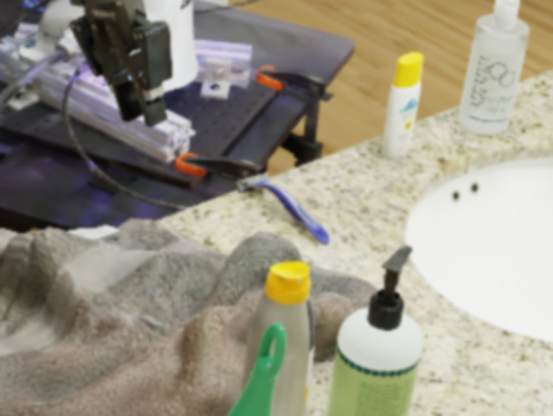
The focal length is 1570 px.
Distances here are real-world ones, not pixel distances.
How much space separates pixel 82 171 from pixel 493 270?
1.613 feet

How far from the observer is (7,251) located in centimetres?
139.1

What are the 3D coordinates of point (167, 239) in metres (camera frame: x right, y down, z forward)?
(-0.104, 0.030, 1.496)

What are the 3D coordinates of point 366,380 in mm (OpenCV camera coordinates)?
(70, 134, 1219)

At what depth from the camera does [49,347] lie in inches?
52.31

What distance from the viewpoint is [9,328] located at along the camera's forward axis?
1348 mm

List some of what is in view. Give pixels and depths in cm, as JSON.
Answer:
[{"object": "white bottle", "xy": [399, 100], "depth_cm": 165.5}, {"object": "clear plastic bottle", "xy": [498, 72], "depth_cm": 171.6}]

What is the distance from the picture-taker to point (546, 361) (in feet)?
4.653

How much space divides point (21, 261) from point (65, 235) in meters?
0.046

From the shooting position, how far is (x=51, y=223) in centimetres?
174.0

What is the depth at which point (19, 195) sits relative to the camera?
1.779m

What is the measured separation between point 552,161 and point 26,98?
644 mm

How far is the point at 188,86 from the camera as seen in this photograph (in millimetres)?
2014

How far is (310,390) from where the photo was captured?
134.8 cm
